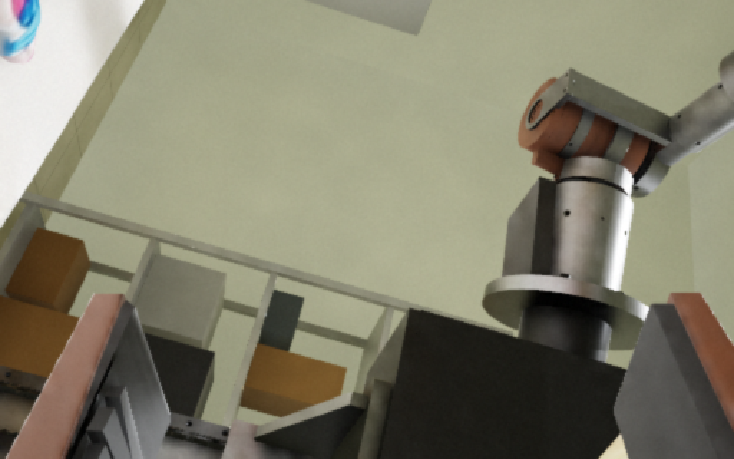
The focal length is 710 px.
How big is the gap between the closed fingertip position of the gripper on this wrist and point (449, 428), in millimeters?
491

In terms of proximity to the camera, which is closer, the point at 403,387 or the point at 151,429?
the point at 151,429

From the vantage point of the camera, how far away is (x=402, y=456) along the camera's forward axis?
21.87 inches

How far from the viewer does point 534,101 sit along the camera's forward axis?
819mm

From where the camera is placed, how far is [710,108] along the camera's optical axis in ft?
2.335

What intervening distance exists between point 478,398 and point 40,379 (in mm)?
480

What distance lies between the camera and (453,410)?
583 millimetres

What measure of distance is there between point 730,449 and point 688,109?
73.3 centimetres

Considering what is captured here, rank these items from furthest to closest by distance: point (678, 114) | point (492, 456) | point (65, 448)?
1. point (678, 114)
2. point (492, 456)
3. point (65, 448)

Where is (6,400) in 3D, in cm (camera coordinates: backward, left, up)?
(-78.7, 39.8, -18.9)

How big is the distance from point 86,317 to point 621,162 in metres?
0.754

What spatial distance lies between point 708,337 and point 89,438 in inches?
3.13

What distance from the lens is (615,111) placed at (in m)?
0.748

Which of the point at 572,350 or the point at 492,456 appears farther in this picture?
the point at 572,350

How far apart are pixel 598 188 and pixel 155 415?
0.690 m

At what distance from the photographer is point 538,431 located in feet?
1.936

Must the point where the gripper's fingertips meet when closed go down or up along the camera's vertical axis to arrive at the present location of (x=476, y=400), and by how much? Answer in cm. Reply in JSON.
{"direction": "down", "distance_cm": 12.2}

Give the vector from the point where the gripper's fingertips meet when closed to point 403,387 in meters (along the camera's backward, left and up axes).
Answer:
(-0.475, -0.026, -0.110)

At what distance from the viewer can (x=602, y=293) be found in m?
0.656

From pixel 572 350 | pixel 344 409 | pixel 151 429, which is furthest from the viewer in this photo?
pixel 572 350

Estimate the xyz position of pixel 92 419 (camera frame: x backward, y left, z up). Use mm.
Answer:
(-85, 33, -23)

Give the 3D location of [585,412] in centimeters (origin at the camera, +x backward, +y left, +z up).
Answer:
(-60.8, -18.6, -15.6)

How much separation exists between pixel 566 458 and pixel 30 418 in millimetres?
563

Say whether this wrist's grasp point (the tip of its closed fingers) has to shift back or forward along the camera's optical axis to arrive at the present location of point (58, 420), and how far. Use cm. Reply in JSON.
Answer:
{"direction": "back", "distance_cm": 2.5}

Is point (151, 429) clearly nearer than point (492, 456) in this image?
Yes

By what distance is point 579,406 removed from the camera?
60.9cm

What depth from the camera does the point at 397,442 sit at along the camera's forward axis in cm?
56.0
